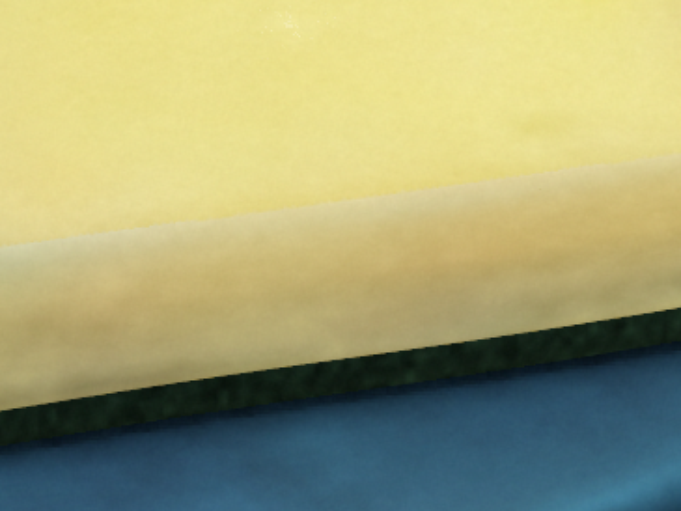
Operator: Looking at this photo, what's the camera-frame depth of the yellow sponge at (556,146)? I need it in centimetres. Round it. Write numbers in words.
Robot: Sixty-five centimetres.
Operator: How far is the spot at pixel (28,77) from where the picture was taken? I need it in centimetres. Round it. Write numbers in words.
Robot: Sixty-six centimetres.
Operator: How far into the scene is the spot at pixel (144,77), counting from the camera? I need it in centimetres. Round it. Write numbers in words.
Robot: Sixty-six centimetres.
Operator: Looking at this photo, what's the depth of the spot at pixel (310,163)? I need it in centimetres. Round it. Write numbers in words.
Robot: Sixty-five centimetres.
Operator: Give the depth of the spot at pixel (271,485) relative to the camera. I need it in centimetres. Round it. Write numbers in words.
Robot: Sixty-five centimetres.
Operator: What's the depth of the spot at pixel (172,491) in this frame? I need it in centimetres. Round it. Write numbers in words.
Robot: Sixty-five centimetres.
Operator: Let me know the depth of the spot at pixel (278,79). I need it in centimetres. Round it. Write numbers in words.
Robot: Sixty-six centimetres.
